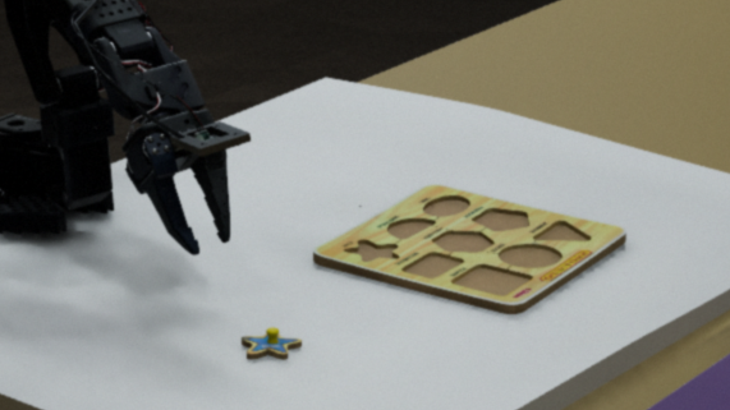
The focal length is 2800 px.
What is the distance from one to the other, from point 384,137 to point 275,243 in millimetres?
266

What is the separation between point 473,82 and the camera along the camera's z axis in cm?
261.9

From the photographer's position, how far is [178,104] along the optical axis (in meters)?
2.09

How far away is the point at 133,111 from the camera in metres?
2.10

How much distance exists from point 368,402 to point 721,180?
1.749 ft

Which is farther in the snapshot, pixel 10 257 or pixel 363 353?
pixel 10 257

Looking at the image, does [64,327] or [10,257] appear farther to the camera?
[10,257]

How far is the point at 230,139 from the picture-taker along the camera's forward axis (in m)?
2.02

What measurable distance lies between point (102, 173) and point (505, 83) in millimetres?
540

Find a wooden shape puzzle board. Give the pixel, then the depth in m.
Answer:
[540, 257], 2.166 m

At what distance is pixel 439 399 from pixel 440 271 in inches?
8.61

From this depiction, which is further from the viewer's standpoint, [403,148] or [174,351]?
[403,148]

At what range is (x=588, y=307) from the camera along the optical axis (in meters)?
2.09

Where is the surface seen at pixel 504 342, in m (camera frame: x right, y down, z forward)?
(0.101, 0.100, 2.023)

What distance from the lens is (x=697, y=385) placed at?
1989 millimetres

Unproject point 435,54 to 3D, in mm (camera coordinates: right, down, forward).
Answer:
(68, -145, 2694)

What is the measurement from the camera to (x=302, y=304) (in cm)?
208.3

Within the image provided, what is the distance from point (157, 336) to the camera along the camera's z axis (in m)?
2.03
